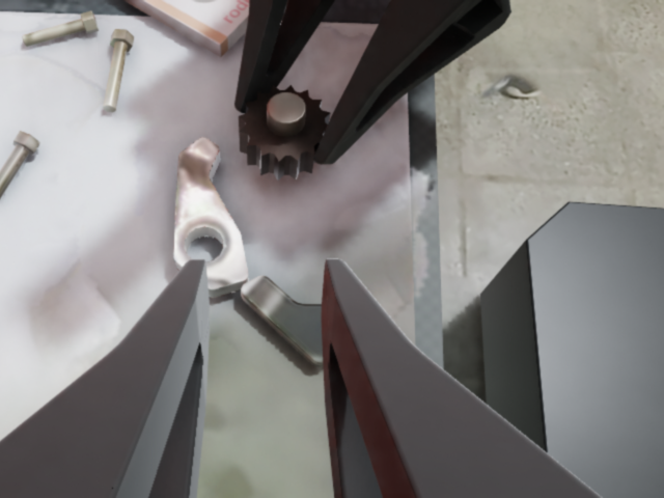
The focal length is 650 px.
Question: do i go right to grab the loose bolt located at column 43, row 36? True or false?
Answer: false

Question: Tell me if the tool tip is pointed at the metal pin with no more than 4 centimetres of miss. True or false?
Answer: true

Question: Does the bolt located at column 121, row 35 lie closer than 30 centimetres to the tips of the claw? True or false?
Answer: true

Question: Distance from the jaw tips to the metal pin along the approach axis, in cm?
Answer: 10.3

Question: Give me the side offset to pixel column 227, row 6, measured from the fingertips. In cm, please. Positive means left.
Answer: +1.6

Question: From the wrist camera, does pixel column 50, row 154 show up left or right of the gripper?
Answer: left

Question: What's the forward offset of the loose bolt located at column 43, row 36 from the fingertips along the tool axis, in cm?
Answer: 18.3

